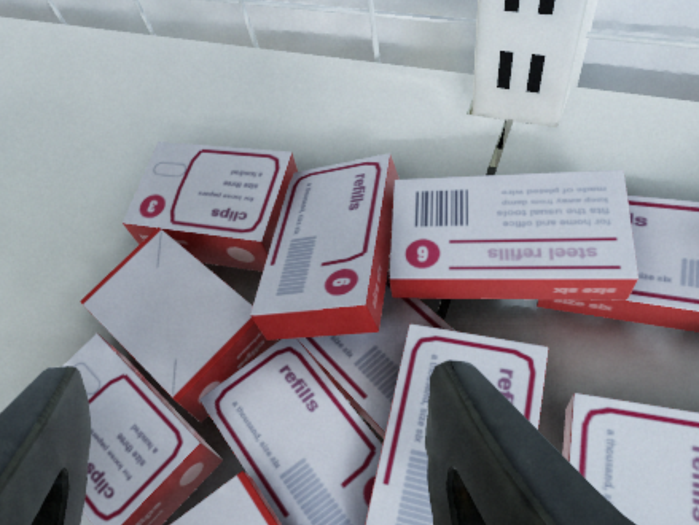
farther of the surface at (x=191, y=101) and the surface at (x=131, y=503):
The surface at (x=191, y=101)
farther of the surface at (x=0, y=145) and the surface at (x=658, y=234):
The surface at (x=0, y=145)
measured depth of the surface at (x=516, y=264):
19.2 centimeters
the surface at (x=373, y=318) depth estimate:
18.4 centimeters
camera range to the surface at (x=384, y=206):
20.8 centimeters
